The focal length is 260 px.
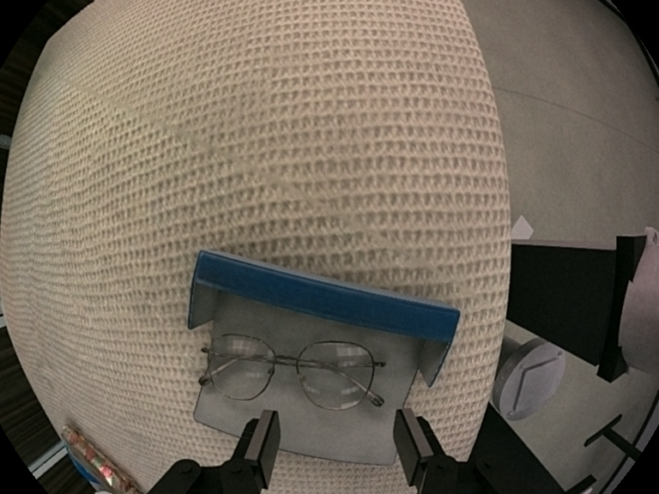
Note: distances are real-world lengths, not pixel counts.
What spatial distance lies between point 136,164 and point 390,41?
238 mm

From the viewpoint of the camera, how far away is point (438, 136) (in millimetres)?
162

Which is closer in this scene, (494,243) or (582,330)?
(494,243)

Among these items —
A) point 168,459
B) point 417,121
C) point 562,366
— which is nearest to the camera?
point 417,121

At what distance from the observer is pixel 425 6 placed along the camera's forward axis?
15.5 cm

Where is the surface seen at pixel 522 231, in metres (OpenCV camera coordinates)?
(0.788, -0.061, 0.845)

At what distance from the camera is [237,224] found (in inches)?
6.70

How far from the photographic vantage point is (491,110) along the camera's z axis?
0.16 meters

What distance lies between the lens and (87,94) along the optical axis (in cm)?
17.2

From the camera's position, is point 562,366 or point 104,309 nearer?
point 104,309

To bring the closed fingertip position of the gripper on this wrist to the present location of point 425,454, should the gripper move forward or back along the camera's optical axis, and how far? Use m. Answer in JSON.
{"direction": "back", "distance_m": 0.035}

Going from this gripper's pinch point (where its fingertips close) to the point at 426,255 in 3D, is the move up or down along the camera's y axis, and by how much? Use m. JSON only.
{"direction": "up", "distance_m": 0.085}

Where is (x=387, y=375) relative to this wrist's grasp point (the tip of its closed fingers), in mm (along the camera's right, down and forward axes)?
(38, 2, 60)

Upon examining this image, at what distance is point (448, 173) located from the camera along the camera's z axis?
0.535 feet

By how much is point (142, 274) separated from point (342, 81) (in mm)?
221

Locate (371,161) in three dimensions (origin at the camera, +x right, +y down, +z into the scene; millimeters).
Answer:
(28, -57, 165)

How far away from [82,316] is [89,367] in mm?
67

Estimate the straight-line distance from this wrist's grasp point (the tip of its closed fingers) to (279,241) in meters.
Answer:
0.12

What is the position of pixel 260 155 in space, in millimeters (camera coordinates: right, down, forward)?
(-48, -64, 168)

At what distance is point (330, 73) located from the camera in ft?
0.54

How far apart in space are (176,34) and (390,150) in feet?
0.81

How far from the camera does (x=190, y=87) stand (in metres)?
0.17

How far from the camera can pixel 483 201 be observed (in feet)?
0.53

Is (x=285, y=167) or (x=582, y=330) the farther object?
(x=582, y=330)

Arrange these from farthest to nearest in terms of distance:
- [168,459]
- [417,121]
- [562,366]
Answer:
[562,366] → [168,459] → [417,121]

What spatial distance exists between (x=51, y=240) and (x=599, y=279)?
64.9cm

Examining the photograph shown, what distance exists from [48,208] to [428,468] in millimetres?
422
